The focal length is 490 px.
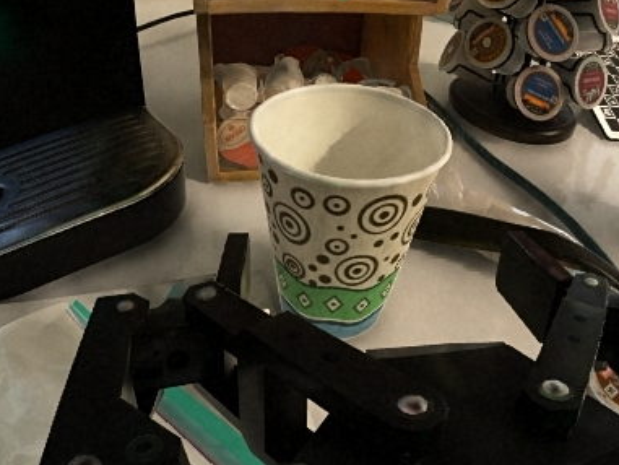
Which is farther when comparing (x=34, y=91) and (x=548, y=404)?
(x=34, y=91)

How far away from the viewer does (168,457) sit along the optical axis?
65 mm

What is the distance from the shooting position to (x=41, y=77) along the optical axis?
1.006 feet

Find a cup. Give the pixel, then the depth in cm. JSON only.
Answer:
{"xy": [338, 215], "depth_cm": 19.1}

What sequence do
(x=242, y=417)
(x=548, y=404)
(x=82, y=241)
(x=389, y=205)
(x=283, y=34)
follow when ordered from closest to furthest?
(x=548, y=404) < (x=242, y=417) < (x=389, y=205) < (x=82, y=241) < (x=283, y=34)

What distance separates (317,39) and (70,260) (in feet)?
1.086

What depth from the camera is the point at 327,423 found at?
0.080 meters

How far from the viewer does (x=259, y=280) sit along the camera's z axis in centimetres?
29.0

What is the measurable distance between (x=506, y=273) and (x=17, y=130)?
33.5 centimetres

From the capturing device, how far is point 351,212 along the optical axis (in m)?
0.189

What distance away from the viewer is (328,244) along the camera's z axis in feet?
0.669

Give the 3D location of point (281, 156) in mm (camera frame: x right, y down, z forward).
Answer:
(-14, -38, 245)

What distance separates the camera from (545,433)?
0.238 ft

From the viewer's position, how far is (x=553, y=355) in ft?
0.273

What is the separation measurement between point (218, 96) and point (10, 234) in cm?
26.9

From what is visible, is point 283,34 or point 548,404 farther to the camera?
point 283,34

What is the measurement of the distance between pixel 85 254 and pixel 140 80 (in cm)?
15.8

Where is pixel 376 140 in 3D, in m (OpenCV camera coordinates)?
(0.035, -0.047, 0.252)
